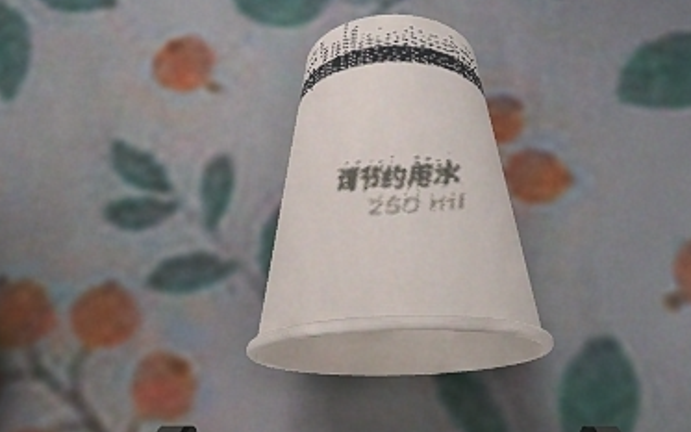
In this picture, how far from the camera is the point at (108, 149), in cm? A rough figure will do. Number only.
21

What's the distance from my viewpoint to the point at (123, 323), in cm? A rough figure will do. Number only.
20

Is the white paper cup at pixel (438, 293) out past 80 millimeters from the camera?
yes

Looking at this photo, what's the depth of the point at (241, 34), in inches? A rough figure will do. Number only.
9

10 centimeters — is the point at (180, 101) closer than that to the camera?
no

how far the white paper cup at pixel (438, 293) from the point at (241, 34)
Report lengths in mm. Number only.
138

